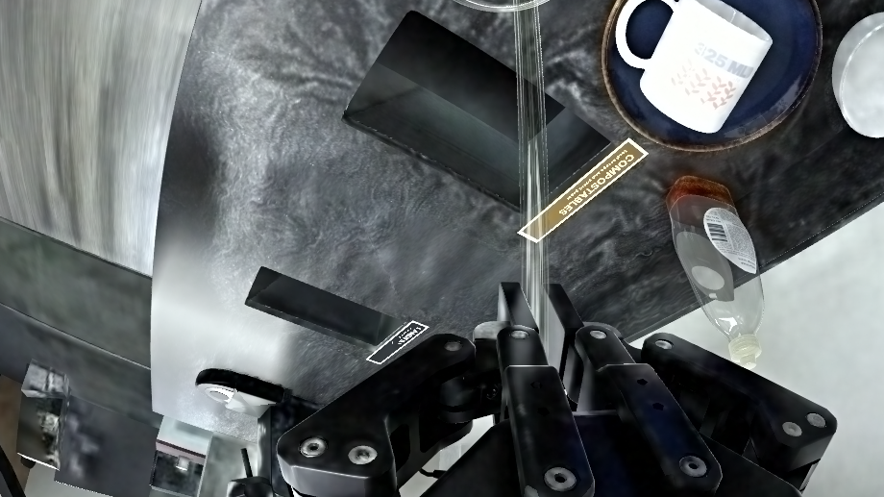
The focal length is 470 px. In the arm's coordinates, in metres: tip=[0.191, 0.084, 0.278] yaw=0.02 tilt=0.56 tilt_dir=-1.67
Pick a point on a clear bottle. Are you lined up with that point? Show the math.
Clear bottle: at (699, 231)
Where the gripper would land: (510, 3)
Gap right in the image ~ 0.210 m
Gap up in the image ~ -0.164 m
Image right, in the arm's axes = (cos(yaw), sin(yaw)) = (cos(0.02), sin(0.02)) = (1.000, 0.020)
Image up, in the arm's axes = (-sin(yaw), cos(yaw)) = (-0.020, 1.000)
Move = gap right * image right + gap up * image up = 0.210 * (1.000, 0.020) + (-0.164) * (-0.020, 1.000) = (0.213, -0.160) m
Target = tip + move = (0.191, 0.084) + (0.213, -0.160) = (0.404, -0.076) m
Length of the move = sqrt(0.213**2 + (-0.160)**2) = 0.266 m
Lined up (within 0.02 m)? 0.266 >= 0.02, so no
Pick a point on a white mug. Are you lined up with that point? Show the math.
White mug: at (711, 75)
Where the gripper would land: (510, 3)
Gap right in the image ~ 0.151 m
Gap up in the image ~ 0.003 m
Image right, in the arm's axes = (cos(yaw), sin(yaw)) = (cos(0.02), sin(0.02)) = (1.000, 0.020)
Image up, in the arm's axes = (-sin(yaw), cos(yaw)) = (-0.020, 1.000)
Move = gap right * image right + gap up * image up = 0.151 * (1.000, 0.020) + 0.003 * (-0.020, 1.000) = (0.151, 0.006) m
Target = tip + move = (0.191, 0.084) + (0.151, 0.006) = (0.342, 0.090) m
Length of the move = sqrt(0.151**2 + 0.006**2) = 0.151 m
Lined up (within 0.02 m)? 0.151 >= 0.02, so no
